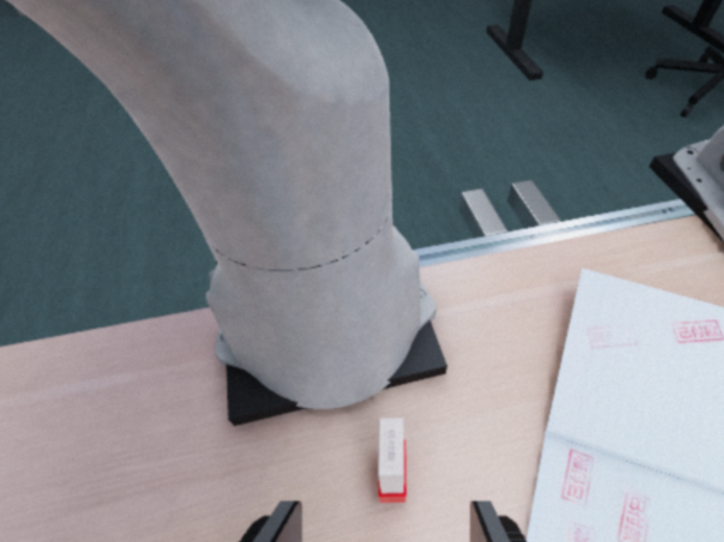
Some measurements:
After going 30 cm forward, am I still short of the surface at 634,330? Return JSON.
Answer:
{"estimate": false}
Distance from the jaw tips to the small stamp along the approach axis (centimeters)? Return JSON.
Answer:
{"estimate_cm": 9.1}
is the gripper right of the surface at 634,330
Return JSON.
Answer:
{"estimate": false}
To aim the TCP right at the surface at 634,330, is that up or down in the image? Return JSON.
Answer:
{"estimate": "up"}
